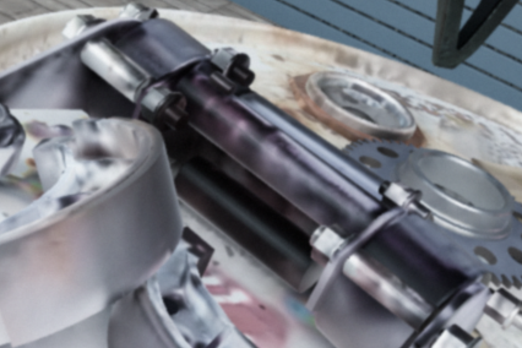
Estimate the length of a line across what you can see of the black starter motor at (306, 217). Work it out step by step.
Actual span ~ 18.4 cm
Edge pixels: (62, 38), (481, 345)
Span in the image = sqrt((481 - 62)**2 + (345 - 38)**2) = 519 px
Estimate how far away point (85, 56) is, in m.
0.333
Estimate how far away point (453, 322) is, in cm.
27.2
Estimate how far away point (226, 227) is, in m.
0.335
